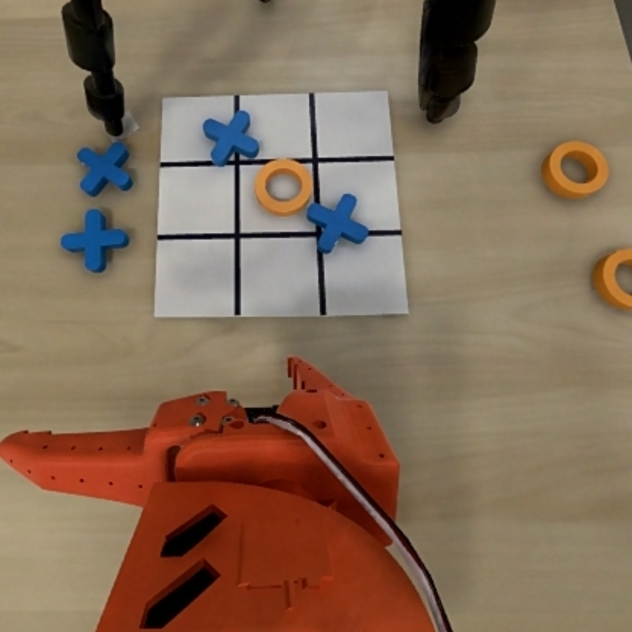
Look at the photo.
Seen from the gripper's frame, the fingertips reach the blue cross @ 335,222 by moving 5.3cm to the right, 7.2cm up and 7.7cm forward.
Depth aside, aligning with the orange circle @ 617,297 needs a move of 24.2cm to the right and 2.3cm up.
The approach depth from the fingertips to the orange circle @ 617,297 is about 5.0cm.
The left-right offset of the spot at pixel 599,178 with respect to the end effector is 24.6cm to the right.
